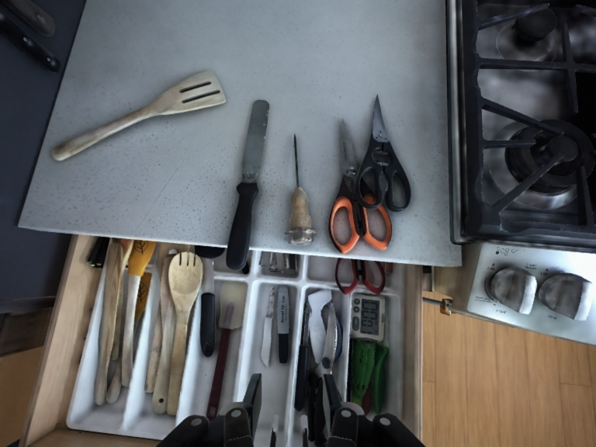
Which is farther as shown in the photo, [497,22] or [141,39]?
[141,39]

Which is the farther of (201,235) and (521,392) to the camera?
(521,392)

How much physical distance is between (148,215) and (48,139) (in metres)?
0.222

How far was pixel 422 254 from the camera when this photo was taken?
37.7 centimetres

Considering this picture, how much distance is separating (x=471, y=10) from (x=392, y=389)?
64.3 centimetres

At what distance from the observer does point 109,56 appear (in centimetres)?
45.2

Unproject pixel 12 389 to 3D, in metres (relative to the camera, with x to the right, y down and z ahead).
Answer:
(-1.307, 0.763, 1.180)

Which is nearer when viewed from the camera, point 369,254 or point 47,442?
point 369,254

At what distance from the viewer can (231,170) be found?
0.407 m

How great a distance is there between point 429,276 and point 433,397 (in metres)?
1.017

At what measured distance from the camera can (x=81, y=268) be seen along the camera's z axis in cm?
47.4

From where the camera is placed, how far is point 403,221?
387 millimetres

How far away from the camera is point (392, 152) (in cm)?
39.5

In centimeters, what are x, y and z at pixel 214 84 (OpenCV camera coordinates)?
(-14.0, -23.4, 43.3)

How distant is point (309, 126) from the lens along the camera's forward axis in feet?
1.375

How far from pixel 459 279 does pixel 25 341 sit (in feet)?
2.387

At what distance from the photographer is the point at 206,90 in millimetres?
428
